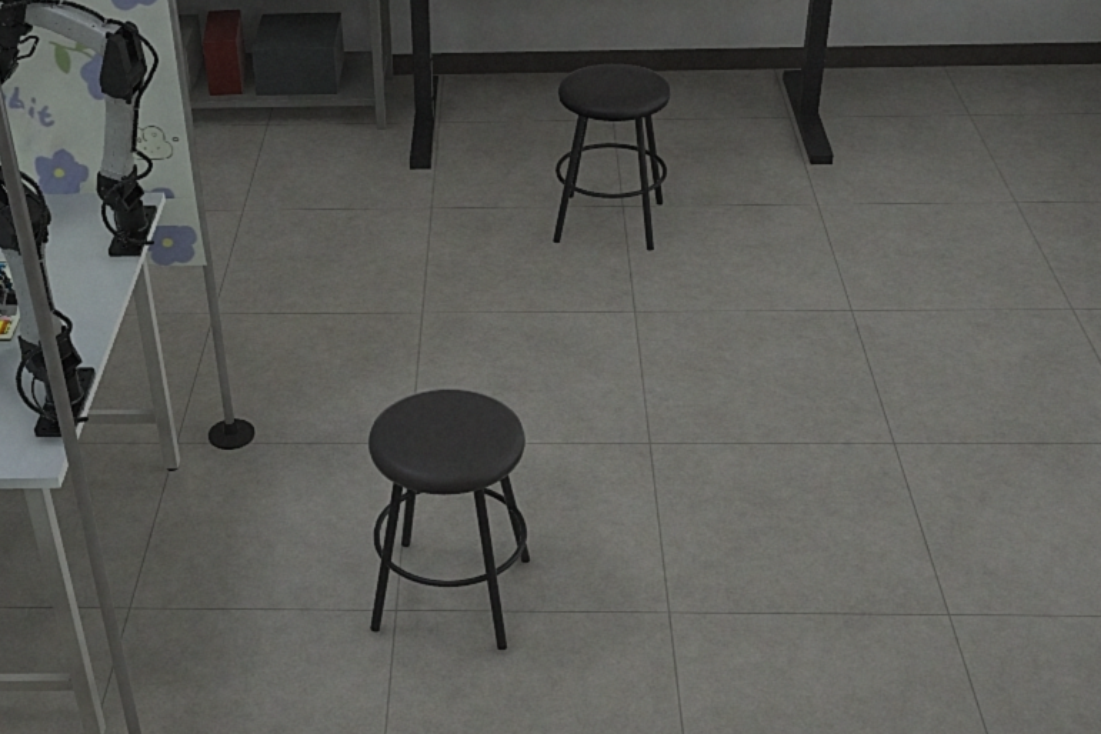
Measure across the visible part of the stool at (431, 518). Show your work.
Actual span ≈ 32.1 cm
Edges: (377, 519), (523, 518)
Apparent span = √((523 - 377)² + (519 - 518)²) = 146 px
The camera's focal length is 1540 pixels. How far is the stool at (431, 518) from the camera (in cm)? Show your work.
Distance from the camera = focal length × actual span / apparent span = 1540 × 32.1 / 146 = 338.6 cm
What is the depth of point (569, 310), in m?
4.347
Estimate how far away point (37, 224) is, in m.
2.604
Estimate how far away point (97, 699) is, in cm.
309.3
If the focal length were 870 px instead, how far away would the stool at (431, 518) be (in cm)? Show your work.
Distance from the camera = focal length × actual span / apparent span = 870 × 32.1 / 146 = 191.3 cm
